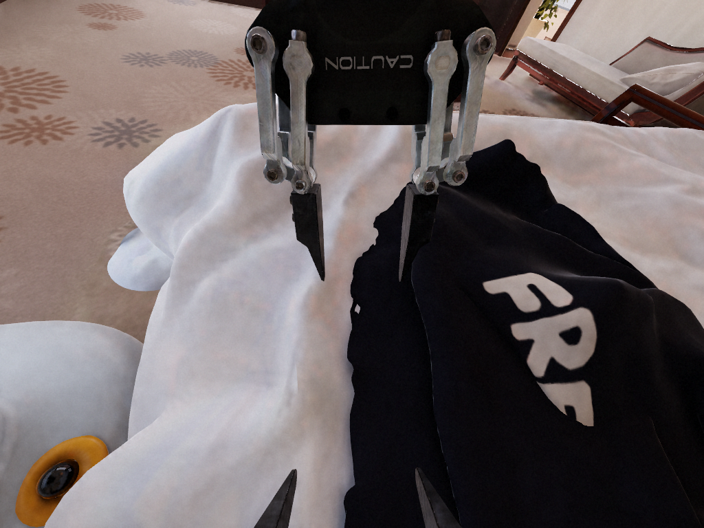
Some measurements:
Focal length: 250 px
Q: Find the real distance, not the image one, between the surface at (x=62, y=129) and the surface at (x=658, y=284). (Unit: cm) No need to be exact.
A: 201
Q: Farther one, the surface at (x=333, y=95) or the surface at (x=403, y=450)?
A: surface at (x=403, y=450)
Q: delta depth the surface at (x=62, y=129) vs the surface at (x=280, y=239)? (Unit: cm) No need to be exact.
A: 91
